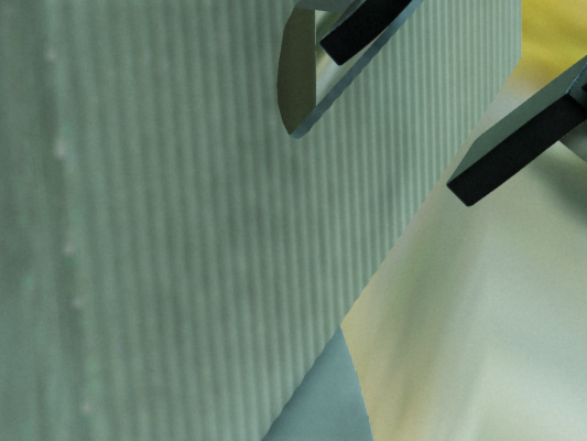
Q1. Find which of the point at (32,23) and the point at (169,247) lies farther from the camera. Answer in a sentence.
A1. Between the point at (32,23) and the point at (169,247), the object deeper in the scene is the point at (169,247).

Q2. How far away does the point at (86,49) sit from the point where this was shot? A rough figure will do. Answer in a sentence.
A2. The camera sees the point at (86,49) at a depth of 24 cm.

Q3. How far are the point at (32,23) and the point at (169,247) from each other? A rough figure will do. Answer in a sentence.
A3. The segment joining the point at (32,23) and the point at (169,247) has a length of 5 cm.

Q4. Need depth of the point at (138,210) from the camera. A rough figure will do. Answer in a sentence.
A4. The z-distance from the camera to the point at (138,210) is 26 cm.

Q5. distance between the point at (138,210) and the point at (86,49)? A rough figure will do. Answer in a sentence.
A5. Measured in 3D, the distance from the point at (138,210) to the point at (86,49) is 3 cm.

